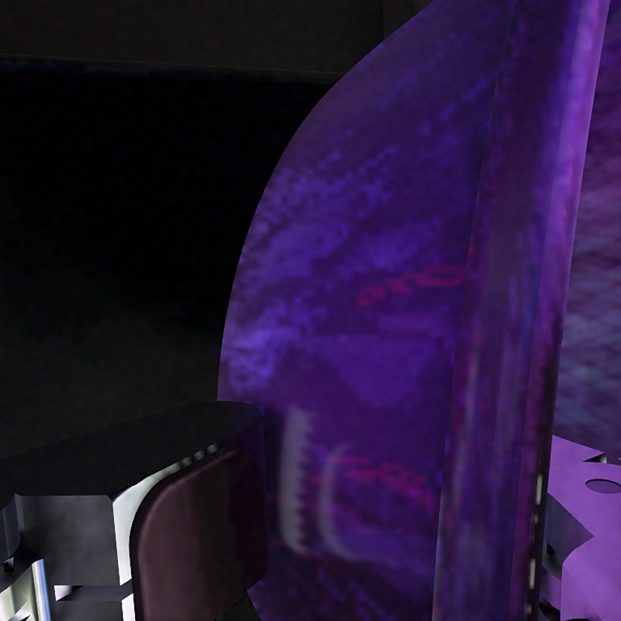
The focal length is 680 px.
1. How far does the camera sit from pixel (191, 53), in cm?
139.4
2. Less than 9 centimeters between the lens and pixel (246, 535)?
no
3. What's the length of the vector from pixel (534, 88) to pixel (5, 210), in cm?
25.5
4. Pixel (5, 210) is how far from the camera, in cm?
28.1
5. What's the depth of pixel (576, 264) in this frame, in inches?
13.6
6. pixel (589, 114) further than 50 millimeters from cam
yes
